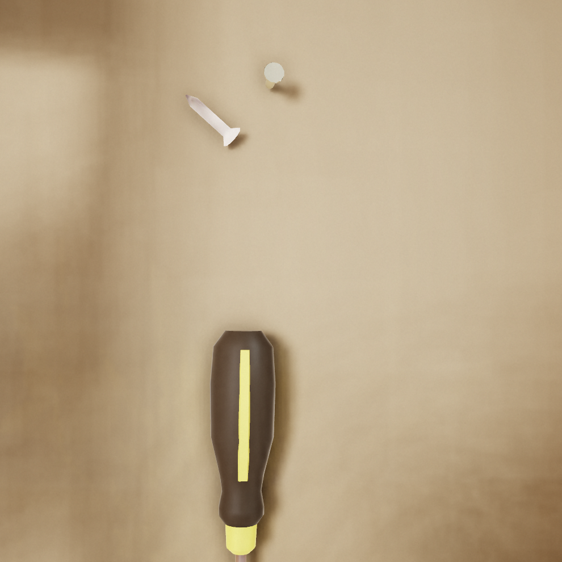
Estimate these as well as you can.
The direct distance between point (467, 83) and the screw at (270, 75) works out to 3.7 in.
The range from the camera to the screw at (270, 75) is 10.1 in.
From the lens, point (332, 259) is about 10.8 in away.
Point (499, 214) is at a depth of 11.4 in.
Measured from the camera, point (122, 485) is 10.0 in away.
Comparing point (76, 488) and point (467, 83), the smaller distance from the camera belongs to point (76, 488).
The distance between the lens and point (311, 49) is 11.0 in.
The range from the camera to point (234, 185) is 10.6 in.
